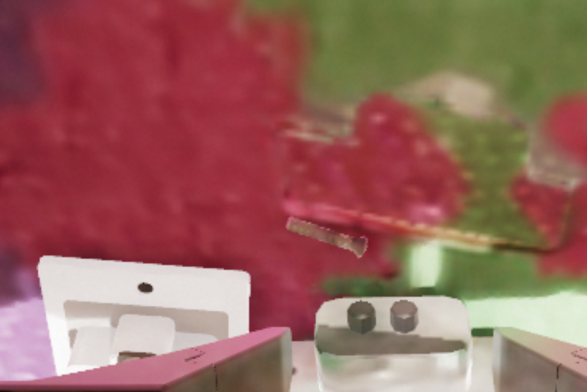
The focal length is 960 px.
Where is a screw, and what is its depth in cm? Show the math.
Location: (302, 226)
Endpoints: (285, 226), (366, 247)
Size in pixels = √((366 - 285)² + (247 - 226)²) = 84 px
Physical size ≈ 1.7 cm
Distance from the camera = focal length × physical size / size in pixels = 960 × 1.7 / 84 = 19.4 cm
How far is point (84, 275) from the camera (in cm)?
20.2
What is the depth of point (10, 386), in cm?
12.3
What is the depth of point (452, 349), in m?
0.20
